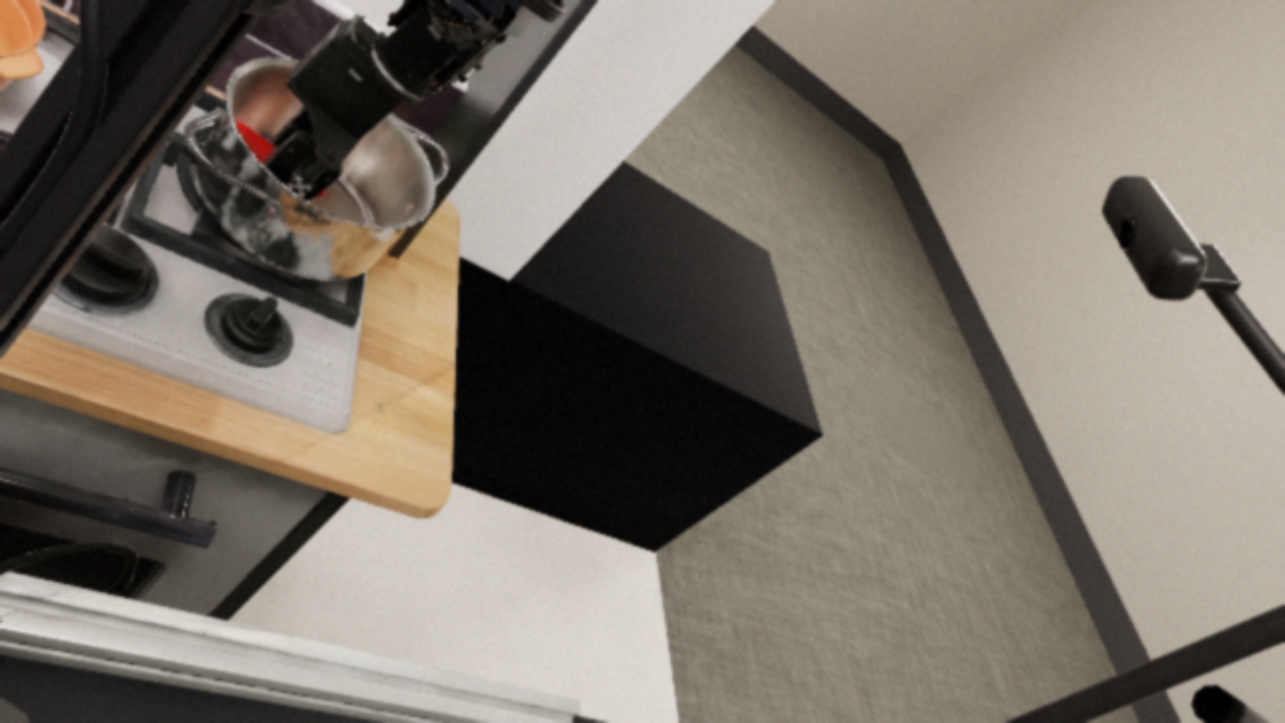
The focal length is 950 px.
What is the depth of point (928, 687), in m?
1.972
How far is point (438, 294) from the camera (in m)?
0.683
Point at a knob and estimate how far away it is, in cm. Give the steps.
Pixel: (251, 320)
Endpoints: (223, 328), (283, 324)
Size in the image = √((283 - 223)² + (328 - 324)²) = 60 px
Real size ≈ 3.1 cm
Depth = focal length · real size / size in the image = 950 · 3.1 / 60 = 49.1 cm
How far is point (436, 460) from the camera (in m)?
0.589
